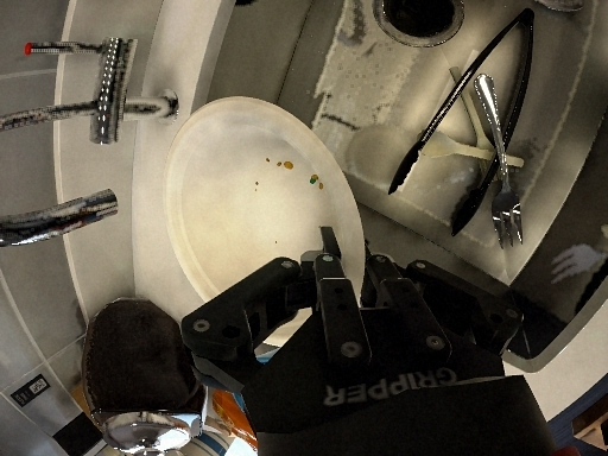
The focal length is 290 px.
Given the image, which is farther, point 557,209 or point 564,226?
point 557,209

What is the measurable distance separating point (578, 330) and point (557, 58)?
0.306m

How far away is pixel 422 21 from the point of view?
28.2cm

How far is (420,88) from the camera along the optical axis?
301 mm

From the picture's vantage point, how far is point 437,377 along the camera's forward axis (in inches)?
2.66

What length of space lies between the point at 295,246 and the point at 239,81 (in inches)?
8.09

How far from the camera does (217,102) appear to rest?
0.447ft

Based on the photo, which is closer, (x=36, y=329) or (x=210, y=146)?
(x=210, y=146)

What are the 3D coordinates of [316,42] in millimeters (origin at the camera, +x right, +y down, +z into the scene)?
(17, -251, 328)

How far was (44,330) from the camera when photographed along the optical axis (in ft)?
0.884

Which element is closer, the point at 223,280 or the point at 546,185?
the point at 223,280

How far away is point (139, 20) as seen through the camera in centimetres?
20.4

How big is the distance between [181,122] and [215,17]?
109 mm

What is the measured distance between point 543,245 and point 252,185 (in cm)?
35.8

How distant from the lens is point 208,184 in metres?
0.202

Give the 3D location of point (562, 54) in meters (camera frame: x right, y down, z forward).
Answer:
(0.314, -0.212, 0.196)

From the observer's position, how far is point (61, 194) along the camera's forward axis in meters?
0.228

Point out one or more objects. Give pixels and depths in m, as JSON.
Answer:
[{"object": "cream fork", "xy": [472, 114], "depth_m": 0.277}, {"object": "silver metal fork", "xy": [507, 198], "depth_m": 0.290}, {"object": "container", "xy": [151, 348], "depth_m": 0.328}, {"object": "cream spoon", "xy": [435, 141], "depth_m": 0.313}]
